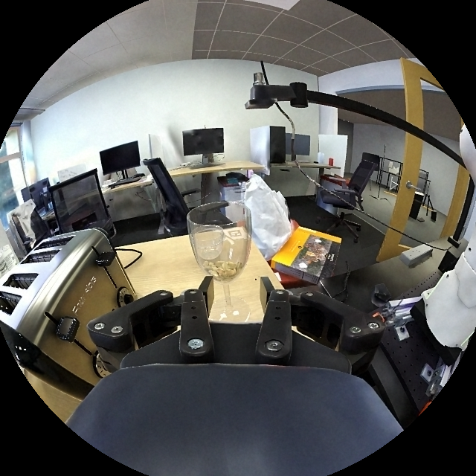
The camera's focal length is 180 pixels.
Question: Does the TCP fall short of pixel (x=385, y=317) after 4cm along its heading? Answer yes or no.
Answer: yes

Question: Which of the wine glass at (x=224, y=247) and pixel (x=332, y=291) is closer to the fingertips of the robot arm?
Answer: the wine glass at (x=224, y=247)

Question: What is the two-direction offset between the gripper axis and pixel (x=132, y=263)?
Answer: 30.2cm left; 5.6cm down

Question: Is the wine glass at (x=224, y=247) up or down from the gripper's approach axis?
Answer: up

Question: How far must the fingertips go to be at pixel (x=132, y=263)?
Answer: 41.4cm

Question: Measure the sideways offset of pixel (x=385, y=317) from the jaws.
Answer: 33.0cm right

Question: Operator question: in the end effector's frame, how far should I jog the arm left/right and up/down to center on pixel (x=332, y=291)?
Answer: 23.1cm right; 10.7cm down

